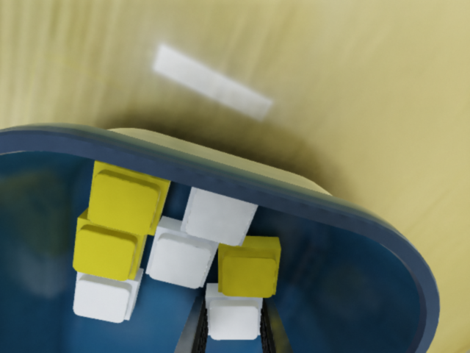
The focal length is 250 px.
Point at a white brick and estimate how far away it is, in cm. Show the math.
Pixel: (186, 258)
Edge pixels: (152, 245), (212, 262)
Span in pixels = sqrt((212 - 152)^2 + (262 - 245)^2) = 62 px
Actual span: about 3.1 cm
Distance from the camera = focal length * actual span / span in pixels = 250 * 3.1 / 62 = 12.5 cm
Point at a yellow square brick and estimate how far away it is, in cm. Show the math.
Pixel: (258, 272)
Edge pixels: (218, 266), (278, 266)
Span in pixels = 278 - 218 = 60 px
Actual span: about 3.1 cm
Distance from the camera = focal length * actual span / span in pixels = 250 * 3.1 / 60 = 12.9 cm
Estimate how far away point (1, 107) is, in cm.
10.9
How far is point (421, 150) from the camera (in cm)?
11.7
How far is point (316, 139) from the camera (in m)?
0.115
